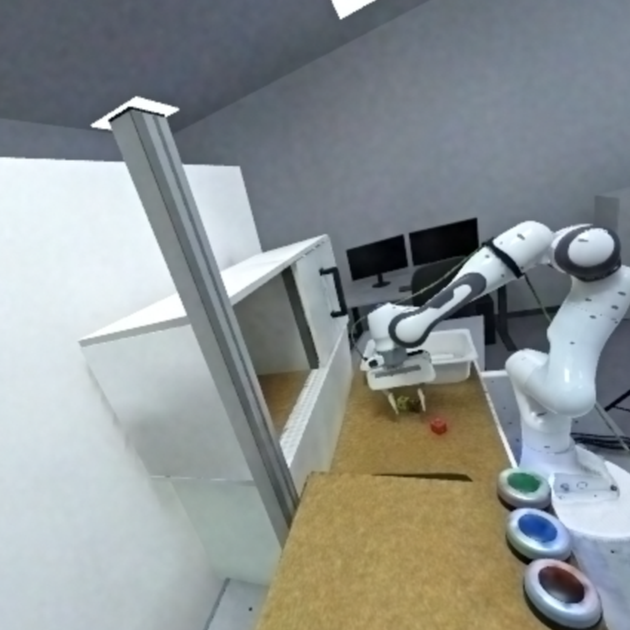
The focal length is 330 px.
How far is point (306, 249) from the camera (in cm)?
111.4
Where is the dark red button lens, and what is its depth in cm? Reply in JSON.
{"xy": [564, 581], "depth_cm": 38.6}
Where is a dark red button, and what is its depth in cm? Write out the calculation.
Position in the image: (575, 617)
Edges: (541, 621), (585, 576)
Size in pixels = √((585 - 541)² + (621 - 576)²) = 63 px
True size ≈ 7.3 cm
Depth = focal length · true size / size in pixels = 330 · 7.3 / 63 = 38.2 cm
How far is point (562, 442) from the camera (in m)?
0.869
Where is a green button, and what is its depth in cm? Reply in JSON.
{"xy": [512, 501], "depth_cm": 50.8}
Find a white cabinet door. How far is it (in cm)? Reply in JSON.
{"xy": [320, 270], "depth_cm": 121.5}
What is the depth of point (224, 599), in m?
0.949
